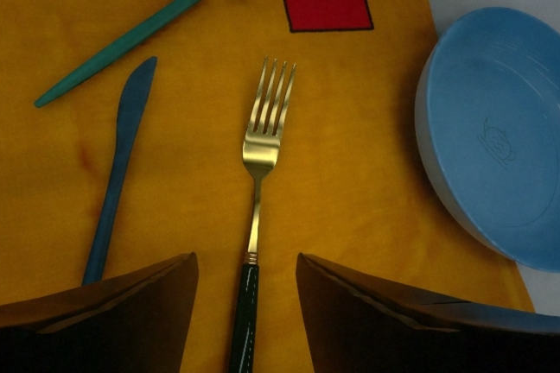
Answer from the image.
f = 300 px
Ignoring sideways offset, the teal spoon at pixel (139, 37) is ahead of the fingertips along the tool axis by 128 mm.
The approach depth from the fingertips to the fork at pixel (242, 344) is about 11 mm.
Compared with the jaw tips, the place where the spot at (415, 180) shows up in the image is higher.
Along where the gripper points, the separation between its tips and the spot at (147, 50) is 131 mm.
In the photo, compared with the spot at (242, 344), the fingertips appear higher.
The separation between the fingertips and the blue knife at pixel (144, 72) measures 136 mm.
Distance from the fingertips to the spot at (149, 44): 153 mm.
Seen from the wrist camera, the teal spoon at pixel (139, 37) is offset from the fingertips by 65 mm left.
